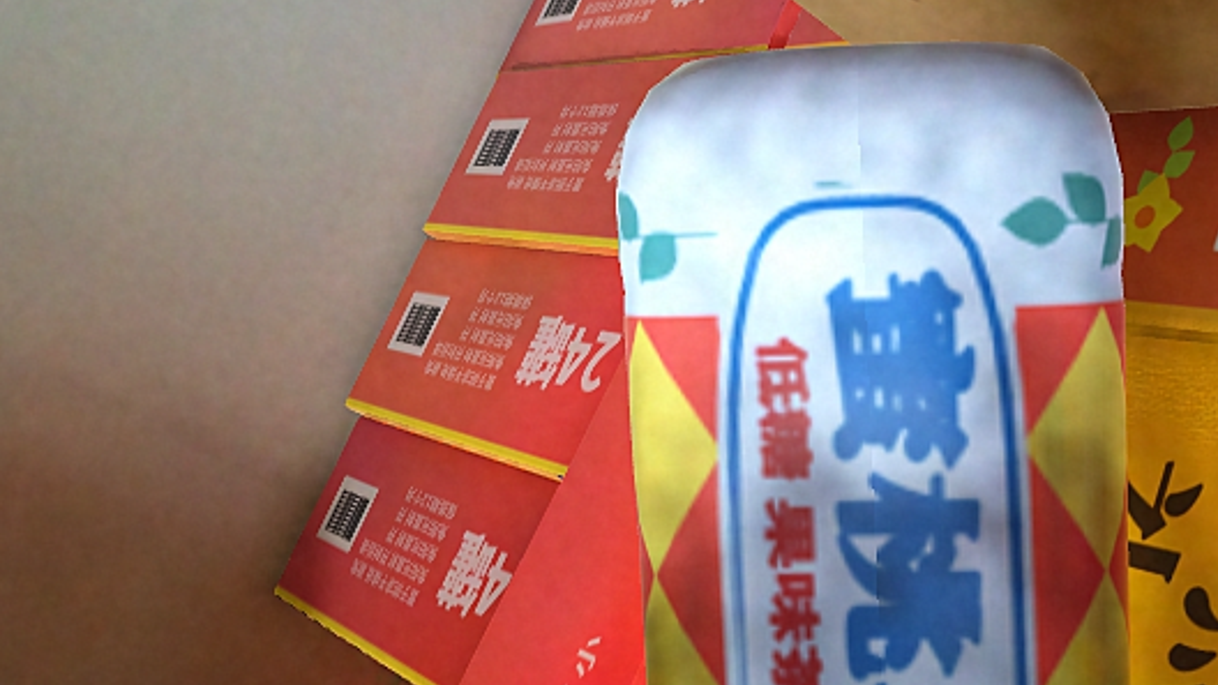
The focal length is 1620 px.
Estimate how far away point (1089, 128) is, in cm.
17.4
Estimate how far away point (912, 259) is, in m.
0.171
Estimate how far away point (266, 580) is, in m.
0.833
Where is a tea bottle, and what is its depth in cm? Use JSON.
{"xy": [806, 326], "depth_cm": 17.2}
